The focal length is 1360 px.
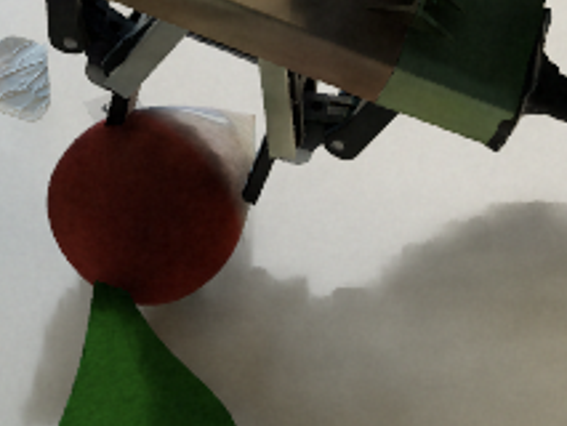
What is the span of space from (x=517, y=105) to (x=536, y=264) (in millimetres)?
201

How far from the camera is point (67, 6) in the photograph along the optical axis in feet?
1.548

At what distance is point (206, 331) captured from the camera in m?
0.543

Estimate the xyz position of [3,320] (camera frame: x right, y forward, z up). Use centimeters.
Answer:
(-11.3, 56.9, -4.4)

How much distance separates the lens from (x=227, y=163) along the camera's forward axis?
520mm

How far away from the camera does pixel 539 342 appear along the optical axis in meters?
0.507

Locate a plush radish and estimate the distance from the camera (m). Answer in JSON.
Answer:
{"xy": [171, 203], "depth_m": 0.499}

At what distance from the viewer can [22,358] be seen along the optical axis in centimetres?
55.3

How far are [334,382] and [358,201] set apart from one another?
9.4 centimetres

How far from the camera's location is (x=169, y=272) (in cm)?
50.7

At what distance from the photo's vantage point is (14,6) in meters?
0.729

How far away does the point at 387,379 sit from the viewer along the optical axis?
509 millimetres

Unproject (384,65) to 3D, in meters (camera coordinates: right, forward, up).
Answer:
(0.025, 0.339, 0.037)

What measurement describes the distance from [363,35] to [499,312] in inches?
8.19
